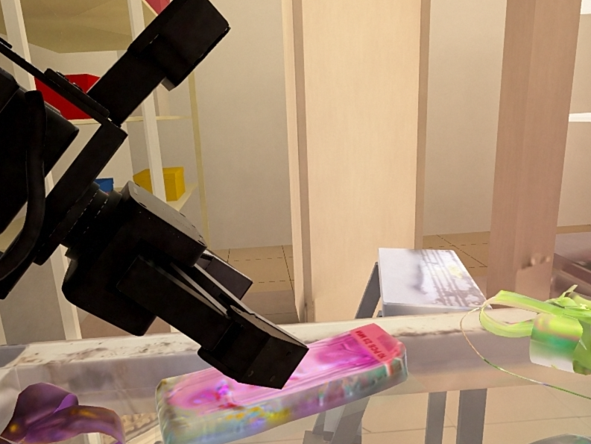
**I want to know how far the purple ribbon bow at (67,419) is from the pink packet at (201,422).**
70 mm

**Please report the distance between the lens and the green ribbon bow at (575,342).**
258 mm

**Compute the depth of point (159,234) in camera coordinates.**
183 mm

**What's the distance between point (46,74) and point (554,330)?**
320 mm

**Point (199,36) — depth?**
186 mm

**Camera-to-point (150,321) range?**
193 mm

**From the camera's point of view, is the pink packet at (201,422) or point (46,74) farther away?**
The pink packet at (201,422)

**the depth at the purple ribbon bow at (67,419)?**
200 mm

